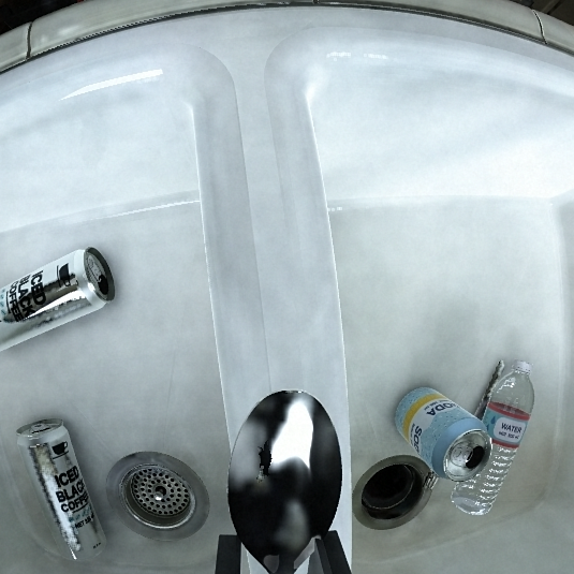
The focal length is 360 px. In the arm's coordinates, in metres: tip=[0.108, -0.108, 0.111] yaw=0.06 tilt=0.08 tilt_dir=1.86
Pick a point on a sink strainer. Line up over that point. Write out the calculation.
Sink strainer: at (155, 503)
Going straight down, the gripper lands at: (273, 487)
Offset right in the image ~ -0.125 m
Offset up in the image ~ -0.156 m
Image right, in the arm's axes = (cos(yaw), sin(yaw)) = (cos(0.06), sin(0.06)) = (0.998, 0.060)
Image up, in the arm's axes = (-sin(yaw), cos(yaw)) = (-0.060, 0.998)
Move = offset right * image right + offset up * image up = -0.125 * (0.998, 0.060) + (-0.156) * (-0.060, 0.998) = (-0.115, -0.163) m
Target = tip + move = (0.108, -0.108) + (-0.115, -0.163) = (-0.007, -0.271) m
Length of the move = sqrt((-0.115)**2 + (-0.163)**2) = 0.199 m
Already lined up (within 0.02 m)? 0.199 >= 0.02, so no
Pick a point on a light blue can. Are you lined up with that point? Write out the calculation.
Light blue can: at (442, 435)
Going straight down, the gripper lands at: (273, 487)
Offset right in the image ~ 0.161 m
Offset up in the image ~ -0.043 m, after correcting for the viewing angle (in raw pixels, the point is above the landing spot)
Image right, in the arm's axes = (cos(yaw), sin(yaw)) = (cos(0.06), sin(0.06)) = (0.998, 0.060)
Image up, in the arm's axes = (-sin(yaw), cos(yaw)) = (-0.060, 0.998)
Move = offset right * image right + offset up * image up = 0.161 * (0.998, 0.060) + (-0.043) * (-0.060, 0.998) = (0.163, -0.033) m
Target = tip + move = (0.108, -0.108) + (0.163, -0.033) = (0.271, -0.141) m
Length of the move = sqrt(0.163**2 + (-0.033)**2) = 0.166 m
Lined up (within 0.02 m)? 0.166 >= 0.02, so no
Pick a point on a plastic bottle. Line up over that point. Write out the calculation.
Plastic bottle: at (515, 389)
Going straight down, the gripper lands at: (273, 487)
Offset right in the image ~ 0.293 m
Offset up in the image ~ -0.025 m, after correcting for the viewing angle (in raw pixels, the point is above the landing spot)
Image right, in the arm's axes = (cos(yaw), sin(yaw)) = (cos(0.06), sin(0.06)) = (0.998, 0.060)
Image up, in the arm's axes = (-sin(yaw), cos(yaw)) = (-0.060, 0.998)
Move = offset right * image right + offset up * image up = 0.293 * (0.998, 0.060) + (-0.025) * (-0.060, 0.998) = (0.294, -0.007) m
Target = tip + move = (0.108, -0.108) + (0.294, -0.007) = (0.402, -0.115) m
Length of the move = sqrt(0.294**2 + (-0.007)**2) = 0.294 m
Already lined up (within 0.02 m)? 0.294 >= 0.02, so no
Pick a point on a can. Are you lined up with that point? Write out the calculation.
Can: at (60, 511)
Going straight down, the gripper lands at: (273, 487)
Offset right in the image ~ -0.203 m
Offset up in the image ~ -0.132 m
Image right, in the arm's axes = (cos(yaw), sin(yaw)) = (cos(0.06), sin(0.06)) = (0.998, 0.060)
Image up, in the arm's axes = (-sin(yaw), cos(yaw)) = (-0.060, 0.998)
Move = offset right * image right + offset up * image up = -0.203 * (0.998, 0.060) + (-0.132) * (-0.060, 0.998) = (-0.195, -0.144) m
Target = tip + move = (0.108, -0.108) + (-0.195, -0.144) = (-0.087, -0.252) m
Length of the move = sqrt((-0.195)**2 + (-0.144)**2) = 0.242 m
Lined up (within 0.02 m)? 0.242 >= 0.02, so no
